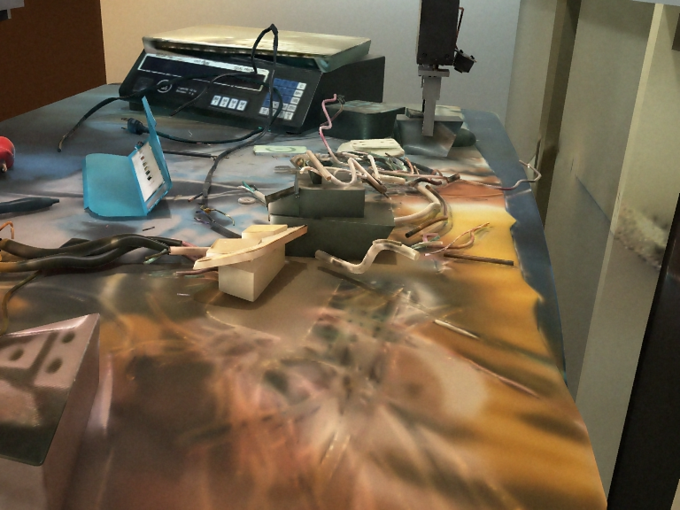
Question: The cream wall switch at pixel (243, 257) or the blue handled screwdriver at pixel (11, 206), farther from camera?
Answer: The blue handled screwdriver

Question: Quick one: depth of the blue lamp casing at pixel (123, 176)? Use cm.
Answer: Roughly 76.8 cm

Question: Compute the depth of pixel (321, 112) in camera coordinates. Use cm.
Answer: Roughly 101.1 cm

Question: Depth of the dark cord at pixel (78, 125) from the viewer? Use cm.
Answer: Roughly 99.9 cm

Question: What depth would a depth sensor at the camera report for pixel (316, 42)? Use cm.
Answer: Roughly 112.9 cm

